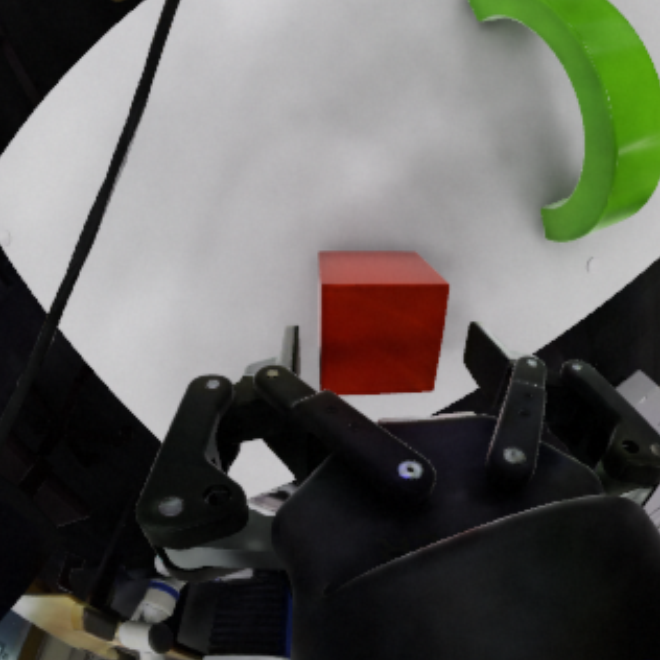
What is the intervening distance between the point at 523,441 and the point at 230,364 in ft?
0.546

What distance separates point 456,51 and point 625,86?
0.087 metres

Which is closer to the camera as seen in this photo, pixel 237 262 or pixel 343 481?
pixel 343 481

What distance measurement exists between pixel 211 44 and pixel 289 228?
10.3 centimetres

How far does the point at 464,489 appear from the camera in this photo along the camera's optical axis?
0.076 metres

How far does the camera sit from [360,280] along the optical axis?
14.1 centimetres

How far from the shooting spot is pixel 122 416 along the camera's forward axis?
4.440 feet

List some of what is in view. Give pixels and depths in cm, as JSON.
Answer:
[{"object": "red cube block", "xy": [391, 291], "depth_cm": 13.9}, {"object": "green arch block", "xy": [623, 99], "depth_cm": 8.7}]

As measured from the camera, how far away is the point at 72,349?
1210mm

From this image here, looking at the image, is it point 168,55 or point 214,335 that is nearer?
point 168,55

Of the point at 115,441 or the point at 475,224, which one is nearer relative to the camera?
the point at 475,224

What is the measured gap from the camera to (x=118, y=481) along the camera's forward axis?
1.539m

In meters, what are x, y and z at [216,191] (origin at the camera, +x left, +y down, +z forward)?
(0.055, -0.068, 0.166)

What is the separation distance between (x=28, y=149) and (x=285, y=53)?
156 mm

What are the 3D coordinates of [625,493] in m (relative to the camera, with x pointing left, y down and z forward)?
(-0.082, 0.046, 0.073)

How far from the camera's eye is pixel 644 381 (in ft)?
3.891

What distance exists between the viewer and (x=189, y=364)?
208 mm

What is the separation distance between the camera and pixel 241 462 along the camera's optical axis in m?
0.244
